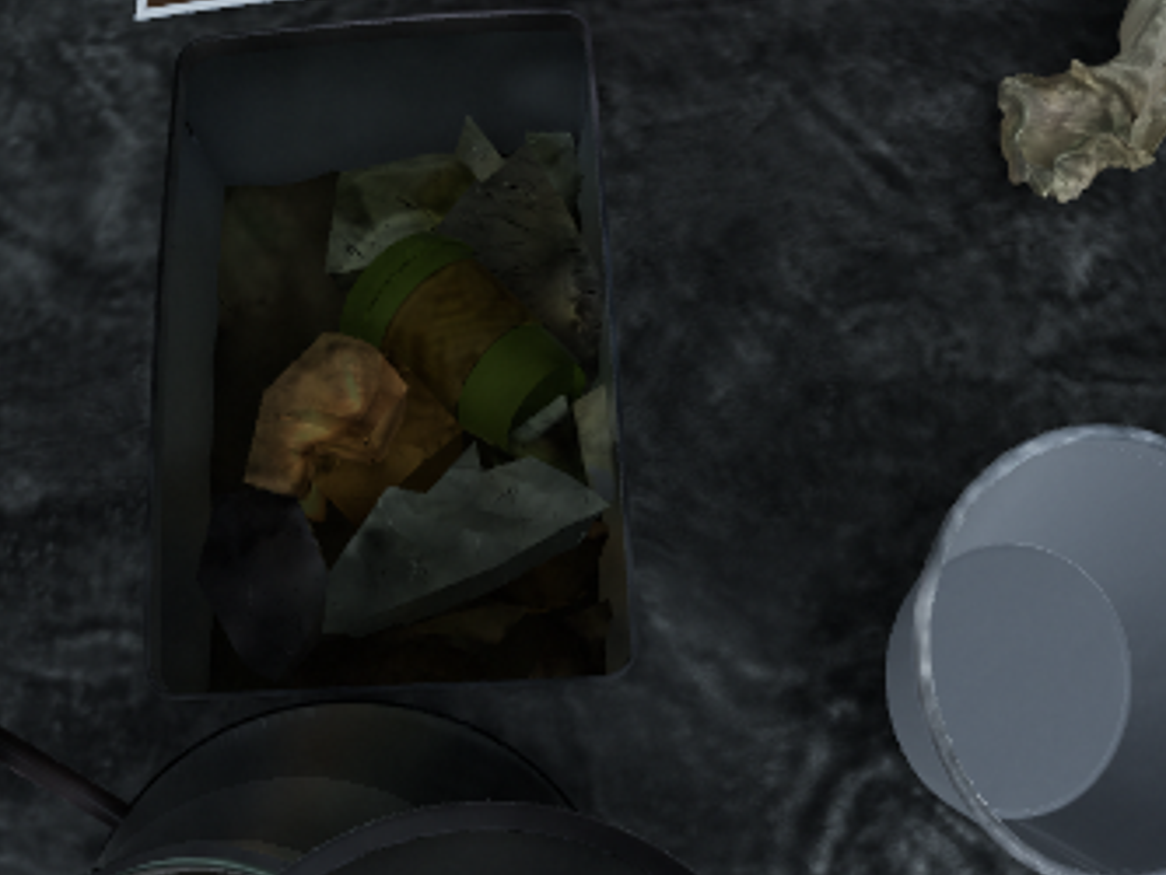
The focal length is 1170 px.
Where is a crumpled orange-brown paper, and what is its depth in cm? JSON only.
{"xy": [337, 393], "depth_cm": 53.6}
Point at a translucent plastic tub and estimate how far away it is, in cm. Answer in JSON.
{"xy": [1101, 764], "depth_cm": 33.3}
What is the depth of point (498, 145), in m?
0.665
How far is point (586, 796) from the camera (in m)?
0.337
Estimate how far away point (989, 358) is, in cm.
35.7
